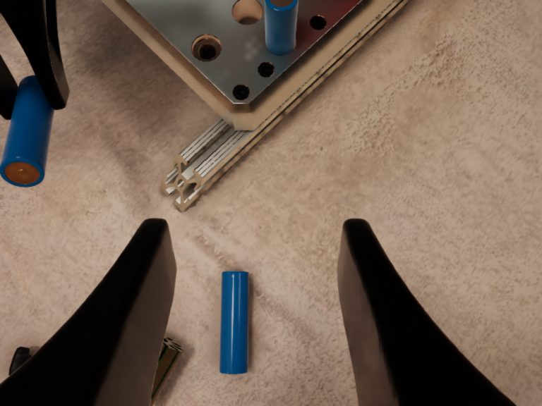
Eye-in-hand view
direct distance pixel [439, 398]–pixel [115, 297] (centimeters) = 6.2
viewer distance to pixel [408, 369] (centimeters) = 8.0
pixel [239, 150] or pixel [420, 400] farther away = pixel [239, 150]
